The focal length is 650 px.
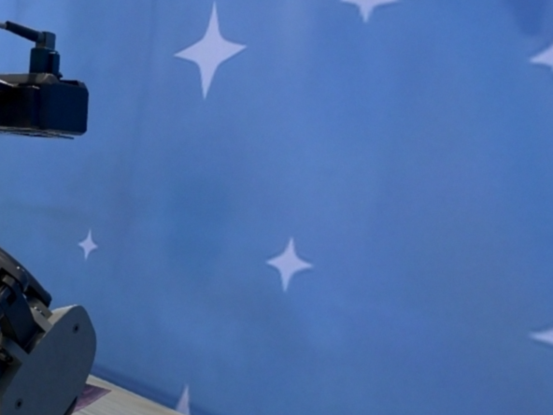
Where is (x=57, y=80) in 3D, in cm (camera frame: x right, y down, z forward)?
(-10.2, -5.9, 29.4)

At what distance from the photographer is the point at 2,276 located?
22.9 cm

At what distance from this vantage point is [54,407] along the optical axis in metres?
0.261

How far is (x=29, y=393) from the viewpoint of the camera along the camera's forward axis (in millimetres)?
244

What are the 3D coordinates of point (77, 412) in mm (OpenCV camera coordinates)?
(-133, 137, 415)

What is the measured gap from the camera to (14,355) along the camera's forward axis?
236 millimetres

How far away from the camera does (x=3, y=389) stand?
232mm

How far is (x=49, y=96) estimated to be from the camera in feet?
0.949

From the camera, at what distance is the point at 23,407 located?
0.793 ft

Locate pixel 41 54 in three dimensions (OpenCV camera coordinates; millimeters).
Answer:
(-110, -71, 294)

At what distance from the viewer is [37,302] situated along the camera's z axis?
0.855 feet

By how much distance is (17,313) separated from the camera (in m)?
0.232
